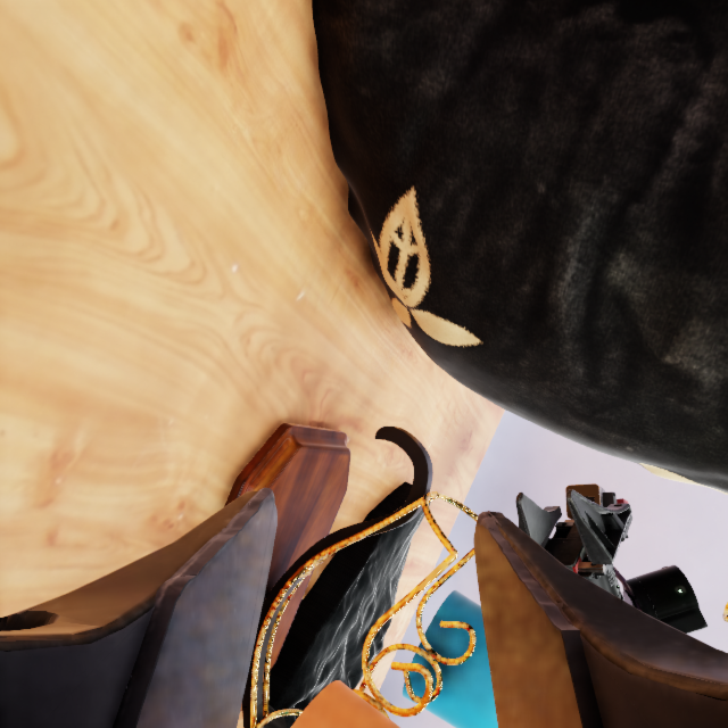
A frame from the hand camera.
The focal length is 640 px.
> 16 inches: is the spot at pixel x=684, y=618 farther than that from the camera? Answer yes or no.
yes
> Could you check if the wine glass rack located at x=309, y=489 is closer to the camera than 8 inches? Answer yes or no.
no
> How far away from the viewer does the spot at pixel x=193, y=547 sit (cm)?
10.5 centimeters
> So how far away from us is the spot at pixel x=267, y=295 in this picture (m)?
0.334 meters
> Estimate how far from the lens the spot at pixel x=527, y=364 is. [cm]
32.6 centimeters
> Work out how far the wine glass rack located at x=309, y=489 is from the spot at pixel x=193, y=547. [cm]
32.1 centimeters
